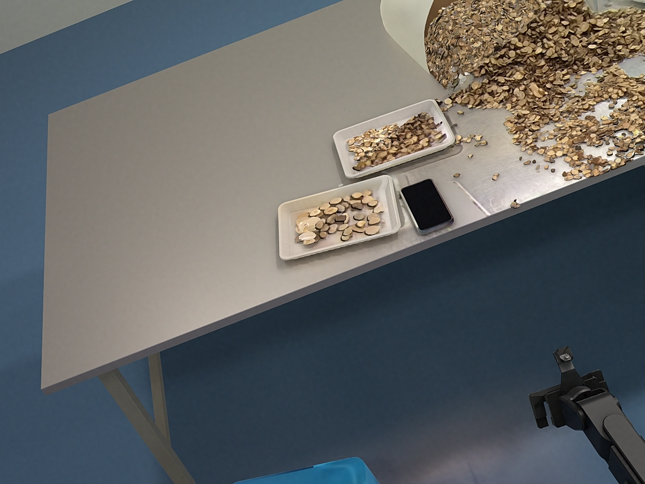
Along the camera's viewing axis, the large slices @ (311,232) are 6ft out.
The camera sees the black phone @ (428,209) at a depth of 6ft.
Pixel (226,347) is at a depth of 9ft.
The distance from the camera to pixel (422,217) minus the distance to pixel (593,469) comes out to -1ft.
